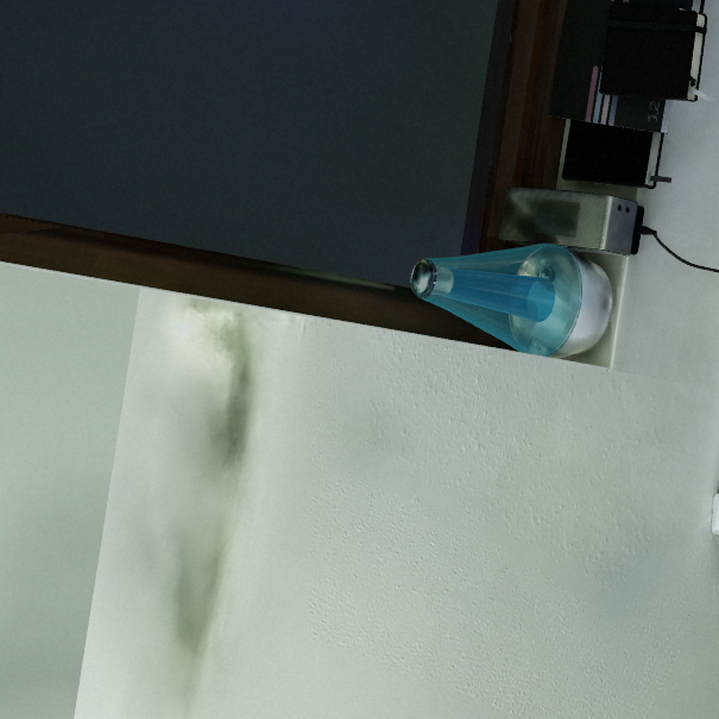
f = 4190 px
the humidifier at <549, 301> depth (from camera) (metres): 4.42
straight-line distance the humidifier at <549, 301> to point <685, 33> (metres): 0.32
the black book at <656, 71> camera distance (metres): 4.41
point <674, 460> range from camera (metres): 4.53
